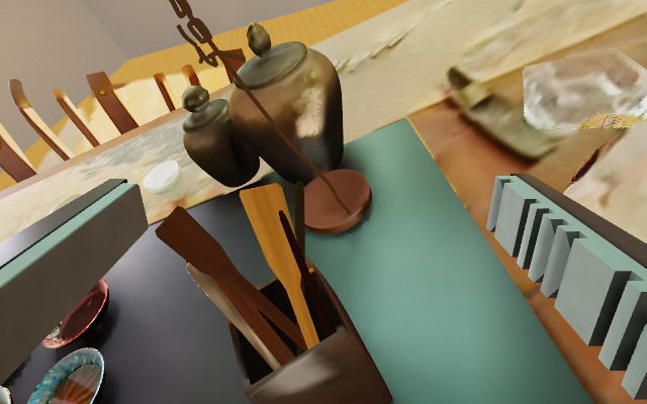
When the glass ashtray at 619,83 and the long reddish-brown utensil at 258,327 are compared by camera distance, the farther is the glass ashtray.
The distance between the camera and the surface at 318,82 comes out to 36.7 centimetres.
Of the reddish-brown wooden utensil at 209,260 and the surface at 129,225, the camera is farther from the reddish-brown wooden utensil at 209,260.
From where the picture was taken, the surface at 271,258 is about 22.5 centimetres away.
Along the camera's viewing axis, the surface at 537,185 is 7.1 centimetres out.
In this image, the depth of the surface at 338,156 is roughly 43.9 centimetres.
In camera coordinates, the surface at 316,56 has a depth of 38.5 centimetres.
